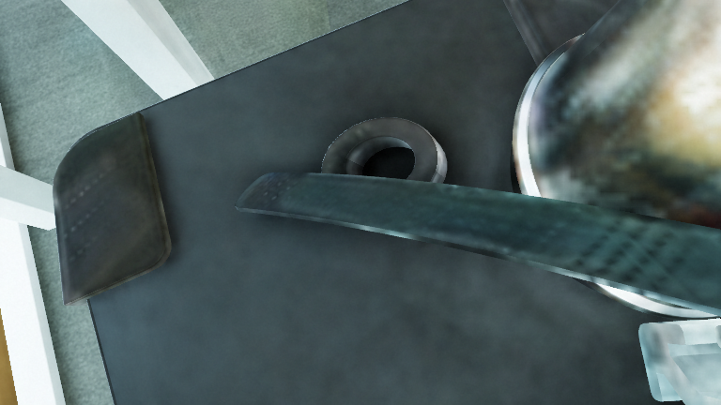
Relative to the camera, is the dark grey ring at column 429, row 151 nearer than point column 663, row 237?
A) Yes
B) No
Answer: B) No
Need the farther of the long flat strip at column 465, row 214 and point column 347, row 98 from the camera.
A) point column 347, row 98
B) the long flat strip at column 465, row 214
Answer: A) point column 347, row 98
What's the length of the vector from the dark grey ring at column 429, row 151 to the long flat strip at column 465, row 214?
A) 0.072 metres
B) 0.018 metres
C) 0.036 metres
Answer: C) 0.036 metres
I need to know which of point column 421, row 162 and point column 690, row 149 is farther from the camera.
A) point column 690, row 149
B) point column 421, row 162
Answer: B) point column 421, row 162
Any idea how far point column 347, row 98 is from point column 593, row 340?
A) 0.142 metres
B) 0.092 metres
C) 0.039 metres
D) 0.060 metres
Answer: B) 0.092 metres
For this photo, is point column 222, row 188 or point column 74, row 386 closer to the camera?
A) point column 74, row 386
B) point column 222, row 188
Answer: B) point column 222, row 188
What's the camera's distance to point column 593, row 340?
A) 0.112 metres
B) 0.051 metres
Answer: A) 0.112 metres
Can you estimate how far point column 222, row 188 is from point column 421, row 162?
A) 0.056 metres
B) 0.036 metres
Answer: A) 0.056 metres
